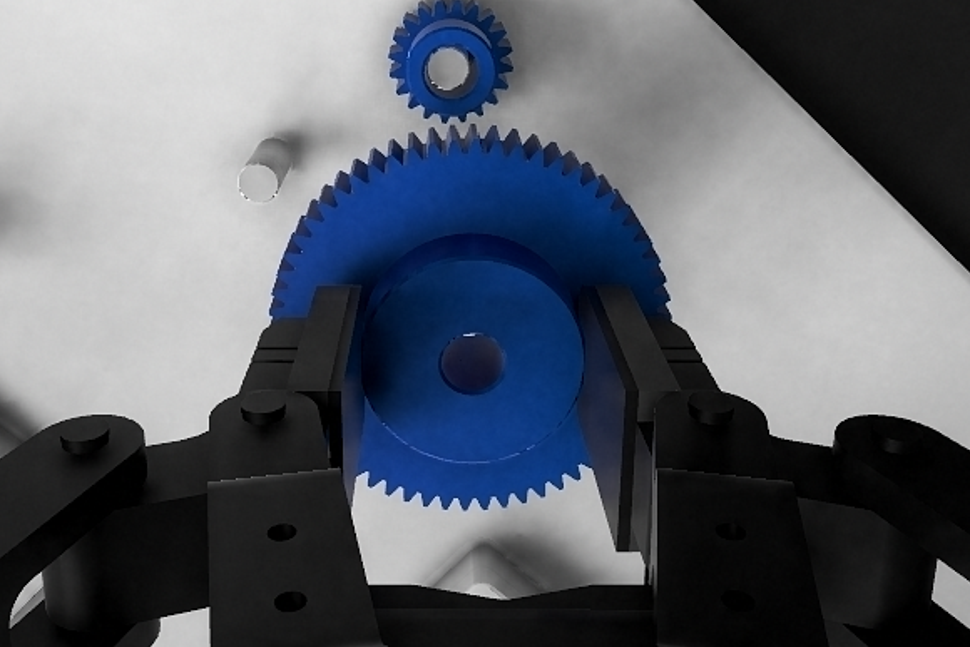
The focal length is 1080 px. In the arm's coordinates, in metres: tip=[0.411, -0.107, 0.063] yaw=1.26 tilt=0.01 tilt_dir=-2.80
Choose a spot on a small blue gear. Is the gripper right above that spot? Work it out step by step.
Small blue gear: pixel (485, 79)
Going straight down, the gripper lands at: (463, 234)
Offset right in the image ~ 0.003 m
Offset up in the image ~ 0.036 m
Image right, in the arm's axes = (cos(yaw), sin(yaw)) = (cos(1.26), sin(1.26)) = (0.306, 0.952)
Image up, in the arm's axes = (-sin(yaw), cos(yaw)) = (-0.952, 0.306)
Move = offset right * image right + offset up * image up = 0.003 * (0.306, 0.952) + 0.036 * (-0.952, 0.306) = (-0.033, 0.014) m
Goal = tip + move = (0.411, -0.107) + (-0.033, 0.014) = (0.378, -0.093) m
Distance to move = sqrt((-0.033)**2 + 0.014**2) = 0.036 m
Lined up (within 0.02 m)? 0.036 >= 0.02, so no
